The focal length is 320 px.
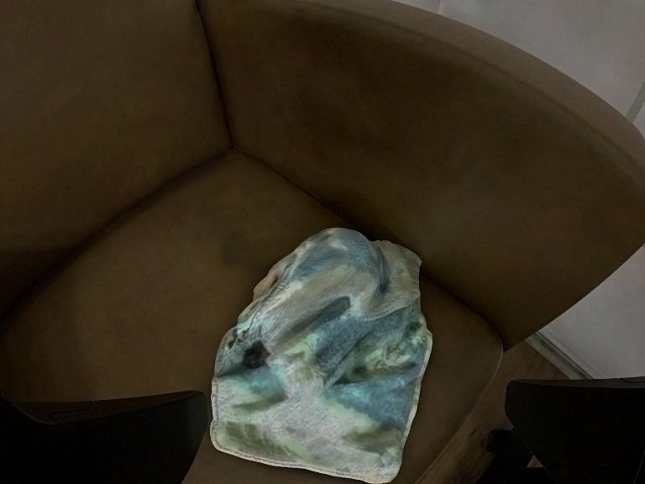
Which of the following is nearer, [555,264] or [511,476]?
[555,264]

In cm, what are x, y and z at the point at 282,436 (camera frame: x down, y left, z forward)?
(15.6, 3.2, 22.5)

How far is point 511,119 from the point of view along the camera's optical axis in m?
0.185

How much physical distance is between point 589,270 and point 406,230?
0.197m

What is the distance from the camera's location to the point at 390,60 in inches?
8.94

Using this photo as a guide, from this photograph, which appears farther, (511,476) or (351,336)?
(511,476)

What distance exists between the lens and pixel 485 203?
0.801ft

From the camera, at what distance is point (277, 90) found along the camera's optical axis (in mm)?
361

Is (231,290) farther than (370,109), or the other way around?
(231,290)

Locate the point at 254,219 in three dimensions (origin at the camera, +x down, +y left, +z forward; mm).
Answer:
(-28, 84, 394)

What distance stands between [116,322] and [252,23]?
14.68 inches

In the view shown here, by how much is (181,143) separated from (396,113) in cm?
33.9

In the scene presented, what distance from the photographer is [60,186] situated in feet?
1.043

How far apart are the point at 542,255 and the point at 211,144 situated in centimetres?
49.1

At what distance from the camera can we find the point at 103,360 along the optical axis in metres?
0.270

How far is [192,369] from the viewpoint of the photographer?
26.9 centimetres

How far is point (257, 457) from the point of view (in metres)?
0.205
